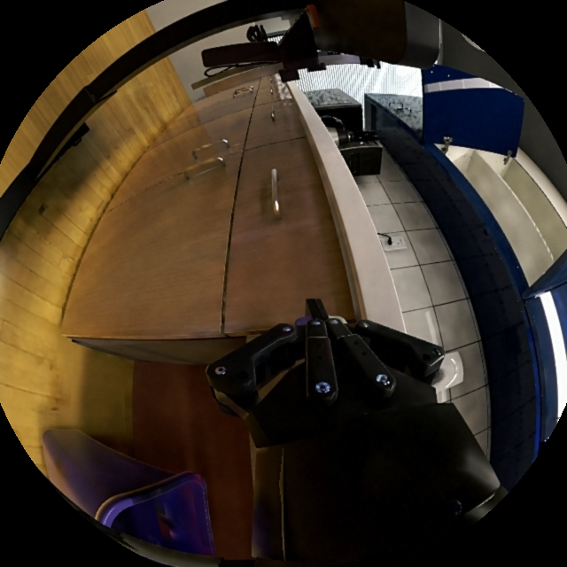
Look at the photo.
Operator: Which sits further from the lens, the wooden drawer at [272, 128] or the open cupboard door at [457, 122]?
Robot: It's the open cupboard door.
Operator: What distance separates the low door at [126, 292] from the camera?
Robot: Somewhere near 323mm.
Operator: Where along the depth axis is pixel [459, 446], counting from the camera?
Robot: I'd say 26mm.
